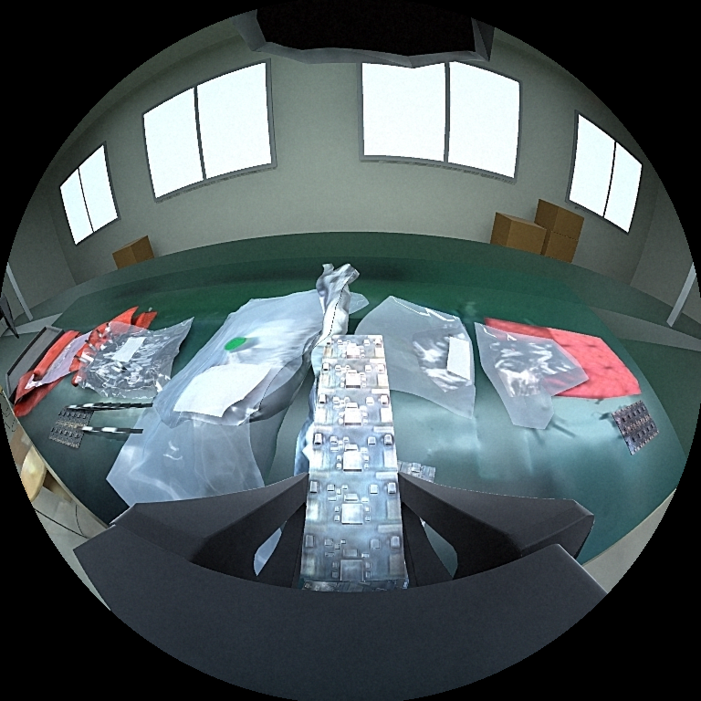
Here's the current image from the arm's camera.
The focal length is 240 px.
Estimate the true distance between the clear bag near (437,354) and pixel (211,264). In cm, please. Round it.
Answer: 63
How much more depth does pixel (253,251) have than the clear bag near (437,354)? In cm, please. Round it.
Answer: 34
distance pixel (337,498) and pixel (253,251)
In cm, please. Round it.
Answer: 69
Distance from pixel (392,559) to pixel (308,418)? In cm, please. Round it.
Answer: 8
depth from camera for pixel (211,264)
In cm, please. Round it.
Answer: 58
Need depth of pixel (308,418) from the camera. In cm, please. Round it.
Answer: 12
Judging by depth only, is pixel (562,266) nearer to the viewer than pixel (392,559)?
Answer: No
